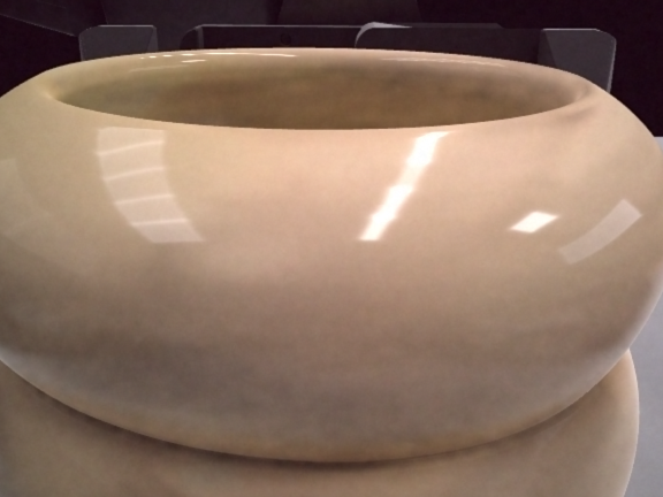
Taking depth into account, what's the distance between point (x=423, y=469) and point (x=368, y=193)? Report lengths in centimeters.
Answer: about 3.1 cm
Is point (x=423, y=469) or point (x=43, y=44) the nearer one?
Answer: point (x=423, y=469)
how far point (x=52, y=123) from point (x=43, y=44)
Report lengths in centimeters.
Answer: about 151.9 cm
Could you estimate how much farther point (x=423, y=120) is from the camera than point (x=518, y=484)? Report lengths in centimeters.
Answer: about 6.8 cm
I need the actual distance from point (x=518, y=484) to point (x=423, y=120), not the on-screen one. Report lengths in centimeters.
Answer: about 8.6 cm
